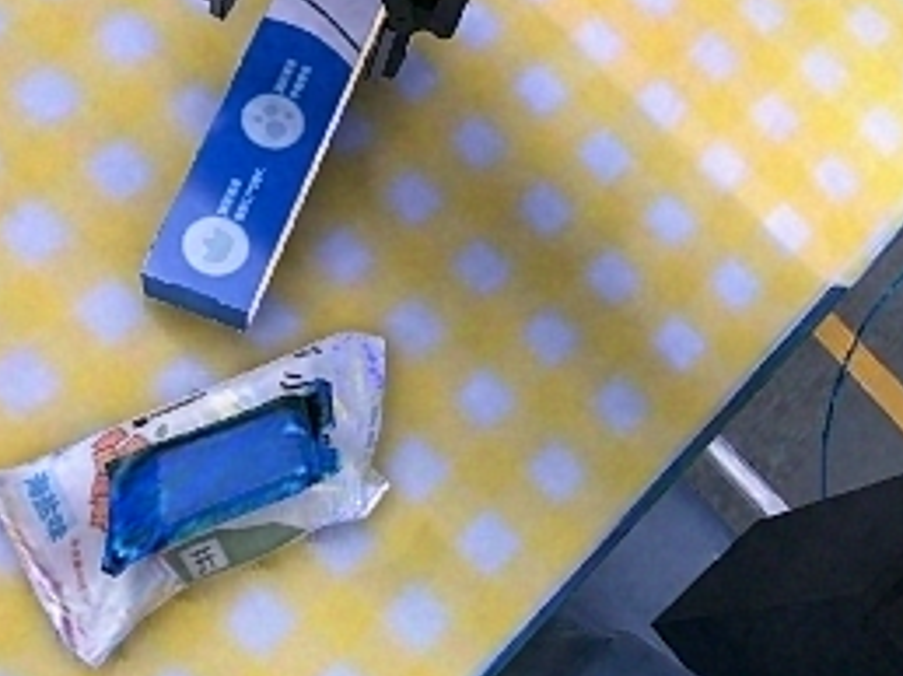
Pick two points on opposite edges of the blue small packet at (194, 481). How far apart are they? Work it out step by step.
Actual size ≈ 10.8 cm
Endpoints: (109, 521), (335, 416)
Size in the image = √((335 - 109)² + (521 - 416)²) = 249 px
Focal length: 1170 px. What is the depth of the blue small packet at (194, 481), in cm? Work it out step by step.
Depth = focal length · actual size / size in the image = 1170 · 10.8 / 249 = 50.7 cm
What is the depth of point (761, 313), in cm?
69.9
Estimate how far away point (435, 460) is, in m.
0.61
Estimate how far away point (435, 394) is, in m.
0.62
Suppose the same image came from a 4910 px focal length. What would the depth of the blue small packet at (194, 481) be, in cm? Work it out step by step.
Depth = focal length · actual size / size in the image = 4910 · 10.8 / 249 = 213.0 cm
